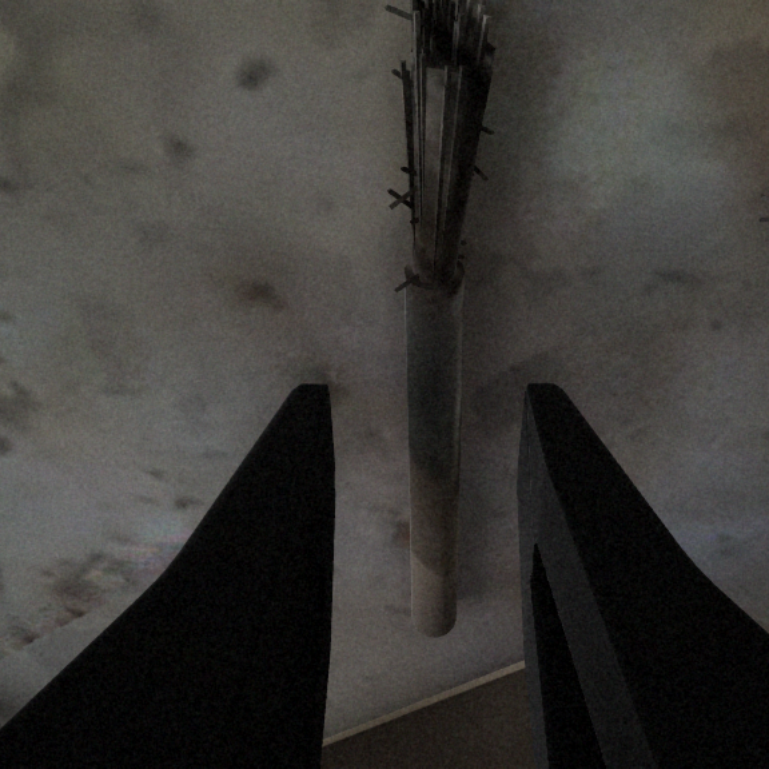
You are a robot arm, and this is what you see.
In the gripper's forward direction, the gap from the tips to the point at [455, 693] measures 0.5 cm.
